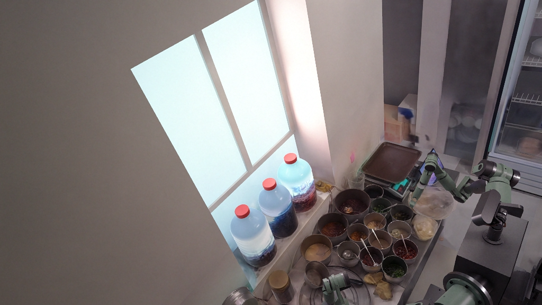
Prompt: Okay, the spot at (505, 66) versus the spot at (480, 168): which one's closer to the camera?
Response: spot at (480, 168)

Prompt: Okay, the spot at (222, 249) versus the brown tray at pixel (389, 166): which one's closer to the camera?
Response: spot at (222, 249)

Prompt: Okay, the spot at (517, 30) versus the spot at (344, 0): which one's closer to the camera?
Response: spot at (344, 0)

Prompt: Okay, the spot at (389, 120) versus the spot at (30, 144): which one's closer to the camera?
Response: spot at (30, 144)

